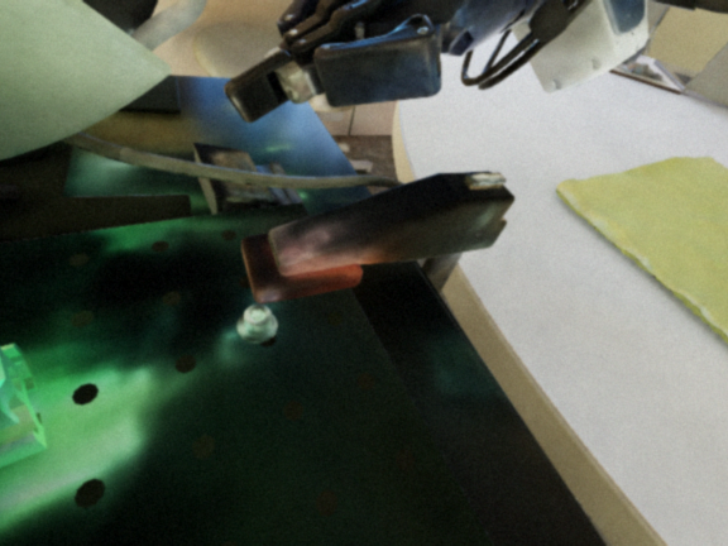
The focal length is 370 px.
Operator: what depth is the grey cable at pixel 169,166 at
In centimetres, please. Just the number.
Robot: 11.6
Operator: What's the depth to the spot at pixel 456,169, in centimetres? Just the number.
Robot: 35.9
Operator: Not the pixel distance, the real one: how far is the spot at pixel 212,521 from the grey cable at pixel 169,166, in centimetres? Just the number.
Robot: 9.9
